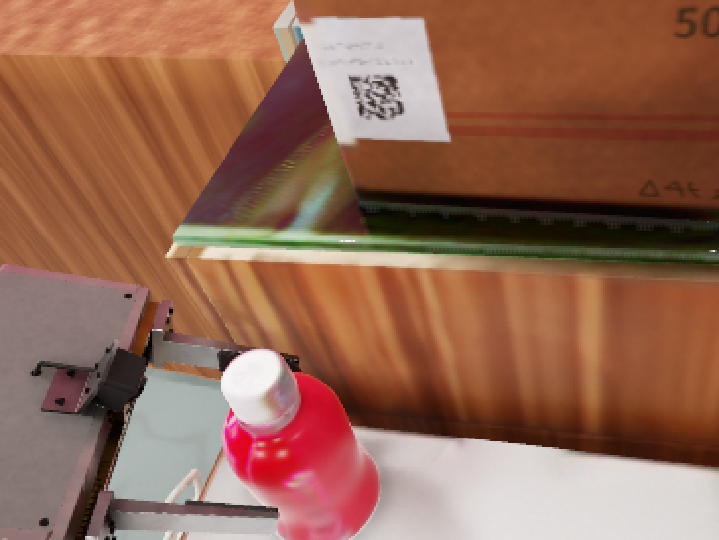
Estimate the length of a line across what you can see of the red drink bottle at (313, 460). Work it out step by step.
Real size ≈ 6.4 cm
Edge pixels: (254, 495), (354, 436)
Size in the image = √((354 − 254)² + (495 − 436)²) = 116 px
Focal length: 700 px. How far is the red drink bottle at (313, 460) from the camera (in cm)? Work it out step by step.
Depth = focal length × real size ÷ size in the image = 700 × 6.4 ÷ 116 = 38.6 cm
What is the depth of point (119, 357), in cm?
35.7
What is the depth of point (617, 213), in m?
0.38
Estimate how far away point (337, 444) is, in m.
0.39
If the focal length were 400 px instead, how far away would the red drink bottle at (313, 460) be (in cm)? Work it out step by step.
Depth = focal length × real size ÷ size in the image = 400 × 6.4 ÷ 116 = 22.1 cm
